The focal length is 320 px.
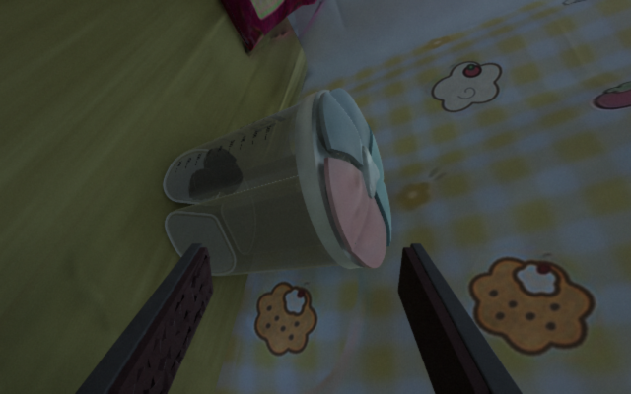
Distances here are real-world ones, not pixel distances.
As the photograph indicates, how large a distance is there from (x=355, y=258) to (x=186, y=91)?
0.740 feet

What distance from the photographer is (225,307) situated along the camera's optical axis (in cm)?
29.0

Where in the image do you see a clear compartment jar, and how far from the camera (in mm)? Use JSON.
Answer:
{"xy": [261, 197], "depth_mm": 206}

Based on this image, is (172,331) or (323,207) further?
(323,207)

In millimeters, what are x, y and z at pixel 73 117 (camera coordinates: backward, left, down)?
(-206, 156, -51)

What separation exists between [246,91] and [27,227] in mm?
278

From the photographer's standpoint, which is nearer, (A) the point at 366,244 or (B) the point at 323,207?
(B) the point at 323,207

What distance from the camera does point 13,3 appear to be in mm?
189

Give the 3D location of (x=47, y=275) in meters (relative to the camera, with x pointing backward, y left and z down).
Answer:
(-0.177, 0.148, 0.043)

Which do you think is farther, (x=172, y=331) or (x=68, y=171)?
(x=68, y=171)

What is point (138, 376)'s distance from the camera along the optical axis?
2.64 inches

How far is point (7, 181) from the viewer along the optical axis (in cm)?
17.0

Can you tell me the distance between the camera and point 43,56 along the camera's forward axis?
198 millimetres

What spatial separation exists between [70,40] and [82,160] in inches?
3.27

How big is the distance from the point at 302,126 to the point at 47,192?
15.3cm

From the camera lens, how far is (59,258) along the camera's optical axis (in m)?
0.184

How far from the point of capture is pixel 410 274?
0.101 m

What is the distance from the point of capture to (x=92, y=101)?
0.220 metres
